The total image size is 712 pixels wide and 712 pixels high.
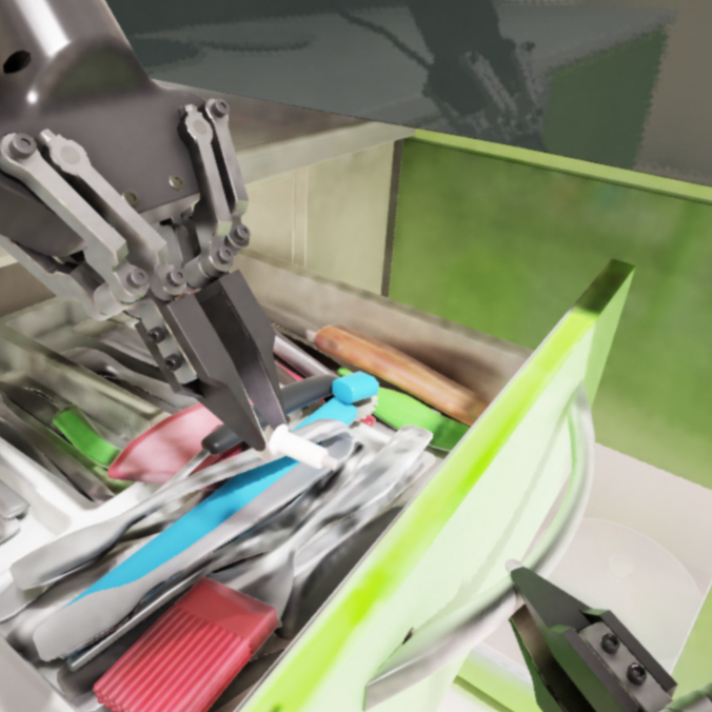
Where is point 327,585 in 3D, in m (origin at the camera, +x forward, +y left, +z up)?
(0.290, 0.012, -0.099)

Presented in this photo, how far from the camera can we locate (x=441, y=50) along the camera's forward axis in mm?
273

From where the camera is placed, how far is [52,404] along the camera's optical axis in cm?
41.8

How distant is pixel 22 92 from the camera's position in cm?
17.7

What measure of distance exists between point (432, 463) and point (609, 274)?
14.9cm

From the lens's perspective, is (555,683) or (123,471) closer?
(555,683)

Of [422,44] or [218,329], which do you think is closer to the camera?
[218,329]

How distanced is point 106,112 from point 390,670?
0.19 m

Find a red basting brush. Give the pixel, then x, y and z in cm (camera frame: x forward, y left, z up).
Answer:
(219, 610), at (26.6, 5.4, -10.0)

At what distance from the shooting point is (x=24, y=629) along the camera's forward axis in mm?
270

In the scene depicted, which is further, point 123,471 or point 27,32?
point 123,471

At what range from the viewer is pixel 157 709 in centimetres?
23.2

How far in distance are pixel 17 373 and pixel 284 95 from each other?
0.27 metres

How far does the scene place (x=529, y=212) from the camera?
21.37 inches

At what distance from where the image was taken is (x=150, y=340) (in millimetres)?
202

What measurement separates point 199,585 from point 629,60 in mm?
272

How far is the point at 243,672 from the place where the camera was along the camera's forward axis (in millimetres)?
256

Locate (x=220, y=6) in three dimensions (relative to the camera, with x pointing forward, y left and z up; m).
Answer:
(0.329, 0.072, 0.187)
